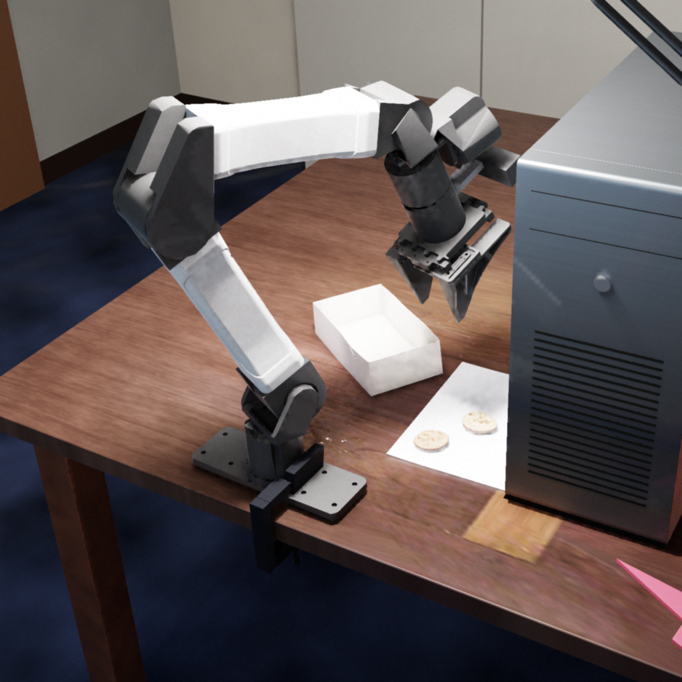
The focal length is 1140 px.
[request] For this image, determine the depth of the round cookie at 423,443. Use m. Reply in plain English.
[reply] 1.31 m from the camera.
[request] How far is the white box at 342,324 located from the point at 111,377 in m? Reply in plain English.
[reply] It comes to 0.32 m.
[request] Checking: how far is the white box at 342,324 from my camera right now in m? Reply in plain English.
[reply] 1.55 m, roughly.
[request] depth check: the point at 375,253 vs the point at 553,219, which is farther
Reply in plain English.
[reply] The point at 375,253, I'd say.
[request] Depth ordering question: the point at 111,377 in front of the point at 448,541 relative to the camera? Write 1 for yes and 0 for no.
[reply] 0
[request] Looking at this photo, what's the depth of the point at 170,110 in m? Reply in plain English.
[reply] Around 1.03 m.
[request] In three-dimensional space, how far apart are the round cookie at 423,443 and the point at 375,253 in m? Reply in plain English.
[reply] Approximately 0.49 m.
